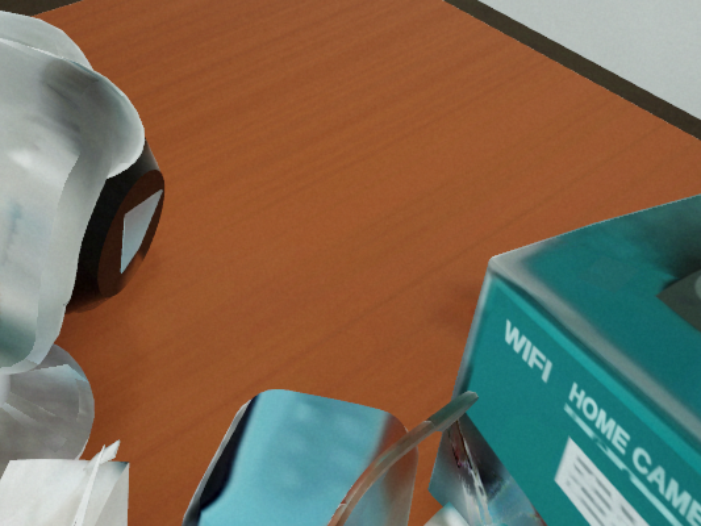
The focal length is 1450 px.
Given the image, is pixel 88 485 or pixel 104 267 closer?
pixel 88 485

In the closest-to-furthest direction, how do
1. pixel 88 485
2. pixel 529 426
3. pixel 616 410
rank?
pixel 88 485 < pixel 616 410 < pixel 529 426

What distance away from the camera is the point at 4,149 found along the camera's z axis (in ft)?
1.422

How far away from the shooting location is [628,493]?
47.8 cm

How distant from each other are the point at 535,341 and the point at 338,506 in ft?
0.338

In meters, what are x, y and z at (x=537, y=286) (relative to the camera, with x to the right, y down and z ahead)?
(0.064, 0.008, 0.494)

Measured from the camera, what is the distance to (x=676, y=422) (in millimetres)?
452

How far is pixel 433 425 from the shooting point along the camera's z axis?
471 millimetres

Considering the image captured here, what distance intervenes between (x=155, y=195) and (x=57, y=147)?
35 mm

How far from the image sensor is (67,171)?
0.444 metres

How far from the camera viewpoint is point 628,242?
51.9 cm

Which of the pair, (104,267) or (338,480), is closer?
(338,480)

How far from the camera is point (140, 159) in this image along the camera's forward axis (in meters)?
0.601

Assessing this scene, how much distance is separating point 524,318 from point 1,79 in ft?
0.619

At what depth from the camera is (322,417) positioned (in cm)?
47.6

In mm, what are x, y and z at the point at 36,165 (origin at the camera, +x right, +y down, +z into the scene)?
(-94, -29, 437)

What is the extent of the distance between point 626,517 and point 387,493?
0.083m

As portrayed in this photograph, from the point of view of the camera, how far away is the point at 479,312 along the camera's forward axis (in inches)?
20.28

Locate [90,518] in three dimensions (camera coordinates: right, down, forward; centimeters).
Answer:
(-7.9, 7.8, 44.3)

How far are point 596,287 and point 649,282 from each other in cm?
2.0

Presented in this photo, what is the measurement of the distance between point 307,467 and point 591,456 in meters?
0.099

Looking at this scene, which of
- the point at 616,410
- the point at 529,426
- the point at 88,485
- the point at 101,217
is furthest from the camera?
the point at 101,217

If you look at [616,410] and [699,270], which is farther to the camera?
[699,270]
